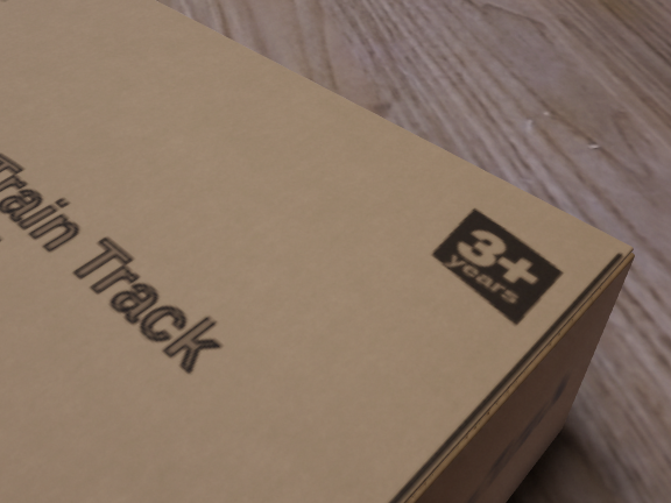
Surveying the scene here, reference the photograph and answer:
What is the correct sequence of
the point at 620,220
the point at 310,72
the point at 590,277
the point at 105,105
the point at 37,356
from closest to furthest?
1. the point at 37,356
2. the point at 590,277
3. the point at 105,105
4. the point at 620,220
5. the point at 310,72

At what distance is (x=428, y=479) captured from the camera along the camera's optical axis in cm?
12.9

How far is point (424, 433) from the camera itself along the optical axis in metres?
0.133

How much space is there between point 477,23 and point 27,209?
232mm

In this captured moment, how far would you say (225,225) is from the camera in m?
0.162

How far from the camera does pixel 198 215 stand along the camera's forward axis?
16.3cm

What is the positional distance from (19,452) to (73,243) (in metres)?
0.044

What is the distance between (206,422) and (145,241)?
0.042 metres

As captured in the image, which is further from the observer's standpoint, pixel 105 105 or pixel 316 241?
pixel 105 105

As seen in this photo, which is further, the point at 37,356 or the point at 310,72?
the point at 310,72

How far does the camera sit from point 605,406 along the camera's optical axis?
0.706 feet

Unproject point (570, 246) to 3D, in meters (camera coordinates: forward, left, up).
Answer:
(0.165, -0.046, 0.001)

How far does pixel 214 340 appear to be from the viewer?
0.142m

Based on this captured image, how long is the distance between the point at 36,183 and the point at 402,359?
0.081m

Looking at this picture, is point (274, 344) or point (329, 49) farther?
point (329, 49)

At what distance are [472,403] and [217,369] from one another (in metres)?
0.042

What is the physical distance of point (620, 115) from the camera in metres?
0.301

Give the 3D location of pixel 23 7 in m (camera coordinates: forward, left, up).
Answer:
(0.213, 0.080, 0.062)

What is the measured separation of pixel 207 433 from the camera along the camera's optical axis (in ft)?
0.426

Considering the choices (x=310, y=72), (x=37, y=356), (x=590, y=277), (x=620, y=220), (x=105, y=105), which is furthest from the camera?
(x=310, y=72)

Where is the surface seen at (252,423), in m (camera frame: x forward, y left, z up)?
(0.132, 0.013, -0.027)

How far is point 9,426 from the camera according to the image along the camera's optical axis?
12.8 centimetres

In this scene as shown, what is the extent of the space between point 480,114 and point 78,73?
154 mm
